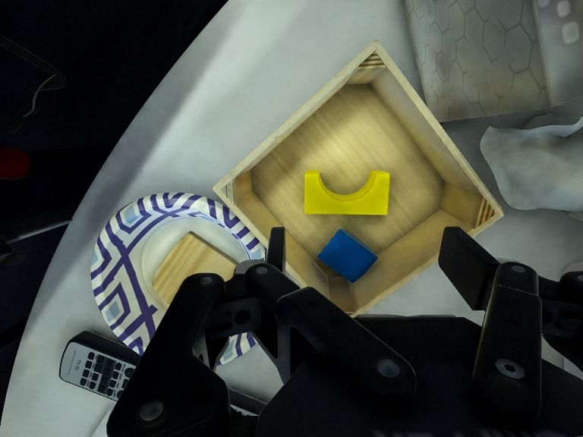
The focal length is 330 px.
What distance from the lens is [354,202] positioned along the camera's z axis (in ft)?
0.774

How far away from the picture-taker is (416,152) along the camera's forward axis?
255 mm

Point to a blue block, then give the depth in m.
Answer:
[339,253], 0.261 m

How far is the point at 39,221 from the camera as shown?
0.861 feet

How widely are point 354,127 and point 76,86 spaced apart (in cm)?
107.5

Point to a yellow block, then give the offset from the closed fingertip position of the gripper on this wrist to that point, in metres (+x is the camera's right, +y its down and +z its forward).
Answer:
[314,188], offset (-0.018, -0.030, 0.066)

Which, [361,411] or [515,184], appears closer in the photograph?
[361,411]

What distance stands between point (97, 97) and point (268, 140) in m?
1.037

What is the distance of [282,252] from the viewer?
5.20 inches

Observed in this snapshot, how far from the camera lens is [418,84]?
246 mm

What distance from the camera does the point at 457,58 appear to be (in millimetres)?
180

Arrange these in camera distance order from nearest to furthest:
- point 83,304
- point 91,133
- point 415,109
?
point 415,109 < point 83,304 < point 91,133

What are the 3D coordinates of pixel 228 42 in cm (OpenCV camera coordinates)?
(-4.7, -13.3, 24.8)

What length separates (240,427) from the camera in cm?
7.2

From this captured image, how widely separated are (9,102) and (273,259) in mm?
1306

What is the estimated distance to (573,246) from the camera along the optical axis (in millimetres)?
268

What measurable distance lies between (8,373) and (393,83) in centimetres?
173.9

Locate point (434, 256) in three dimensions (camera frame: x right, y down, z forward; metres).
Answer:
(0.093, 0.024, 0.213)

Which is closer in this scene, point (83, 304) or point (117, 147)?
point (117, 147)
